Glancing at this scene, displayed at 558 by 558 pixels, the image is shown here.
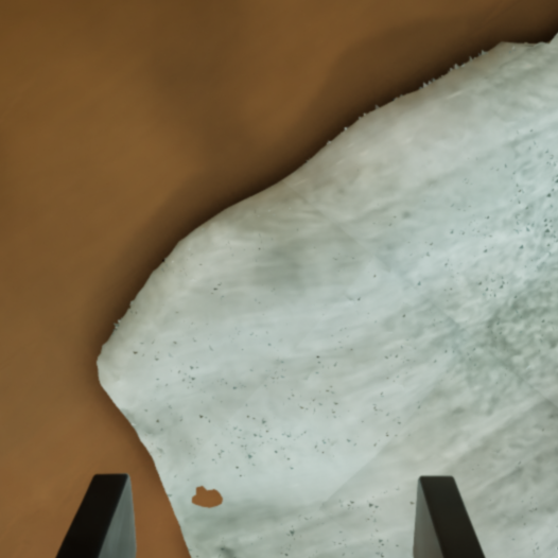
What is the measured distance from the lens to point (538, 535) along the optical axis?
196mm

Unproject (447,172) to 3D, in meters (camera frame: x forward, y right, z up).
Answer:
(0.177, 0.042, 0.027)

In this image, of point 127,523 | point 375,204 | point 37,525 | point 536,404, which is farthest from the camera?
point 37,525

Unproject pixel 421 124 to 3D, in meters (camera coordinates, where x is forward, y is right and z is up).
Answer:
(0.174, 0.035, 0.038)

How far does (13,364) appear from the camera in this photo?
21.0cm

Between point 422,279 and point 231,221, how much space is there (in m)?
0.054

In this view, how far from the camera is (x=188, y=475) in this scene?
21.5 cm

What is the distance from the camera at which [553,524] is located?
0.642ft

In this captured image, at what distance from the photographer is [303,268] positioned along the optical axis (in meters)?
0.185

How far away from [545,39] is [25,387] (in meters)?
0.177

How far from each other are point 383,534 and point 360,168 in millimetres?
108

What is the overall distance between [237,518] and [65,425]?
60 millimetres

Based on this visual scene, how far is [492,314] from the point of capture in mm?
198

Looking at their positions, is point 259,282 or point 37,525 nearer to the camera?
point 259,282

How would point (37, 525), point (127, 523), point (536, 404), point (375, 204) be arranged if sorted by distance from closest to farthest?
point (127, 523) < point (375, 204) < point (536, 404) < point (37, 525)

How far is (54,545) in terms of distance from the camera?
0.222 meters

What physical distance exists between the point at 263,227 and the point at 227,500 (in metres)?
0.088

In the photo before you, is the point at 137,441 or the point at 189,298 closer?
the point at 189,298

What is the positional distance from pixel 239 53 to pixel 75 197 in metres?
0.061

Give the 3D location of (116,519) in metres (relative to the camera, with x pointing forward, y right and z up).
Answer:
(0.133, -0.031, -0.045)

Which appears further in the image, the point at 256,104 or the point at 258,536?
the point at 258,536

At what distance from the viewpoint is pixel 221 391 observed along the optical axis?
20.2 cm

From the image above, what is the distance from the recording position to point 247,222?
0.614ft
